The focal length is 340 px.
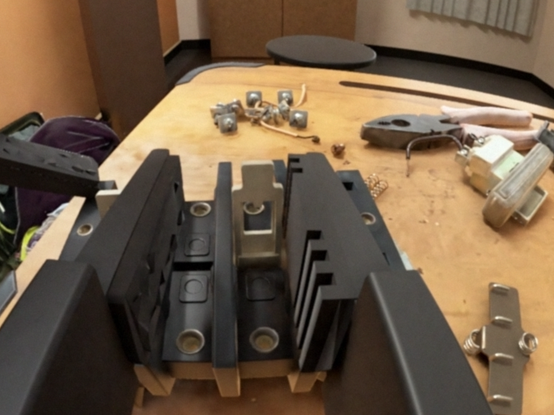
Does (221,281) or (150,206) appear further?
(221,281)

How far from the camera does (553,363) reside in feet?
0.341

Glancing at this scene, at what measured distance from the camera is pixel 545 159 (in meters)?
0.169

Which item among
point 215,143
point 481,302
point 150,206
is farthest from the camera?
point 215,143

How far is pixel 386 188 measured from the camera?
0.185 metres

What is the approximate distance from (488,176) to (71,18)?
1.684 m

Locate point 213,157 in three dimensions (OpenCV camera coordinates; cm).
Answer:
(-4.0, -3.1, 21.0)

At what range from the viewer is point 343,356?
1.46 inches

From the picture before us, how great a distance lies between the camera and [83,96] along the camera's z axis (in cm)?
141.1

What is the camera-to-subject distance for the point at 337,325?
3.5cm

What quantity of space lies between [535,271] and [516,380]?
0.074m

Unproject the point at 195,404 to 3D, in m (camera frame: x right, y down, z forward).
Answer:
(-0.025, 0.067, 0.099)

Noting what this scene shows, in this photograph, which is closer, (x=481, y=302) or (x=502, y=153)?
(x=481, y=302)

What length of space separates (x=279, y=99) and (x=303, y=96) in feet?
0.079

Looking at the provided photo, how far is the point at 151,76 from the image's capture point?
5.690 ft

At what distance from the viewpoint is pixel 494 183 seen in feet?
0.575

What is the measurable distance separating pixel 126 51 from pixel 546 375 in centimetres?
169.8
